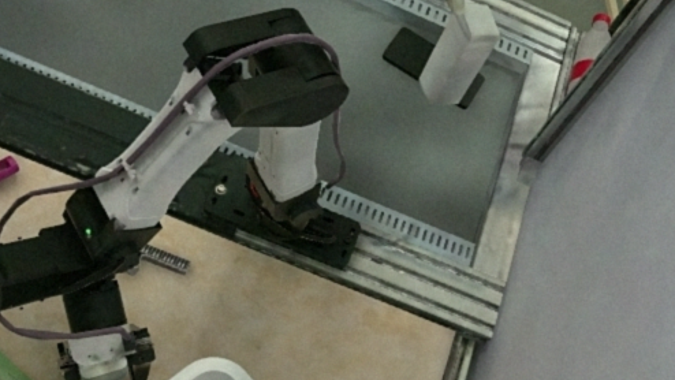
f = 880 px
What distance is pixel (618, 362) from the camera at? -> 73.8 cm.
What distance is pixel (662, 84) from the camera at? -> 91.2 cm.
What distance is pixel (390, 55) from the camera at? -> 139.2 cm.
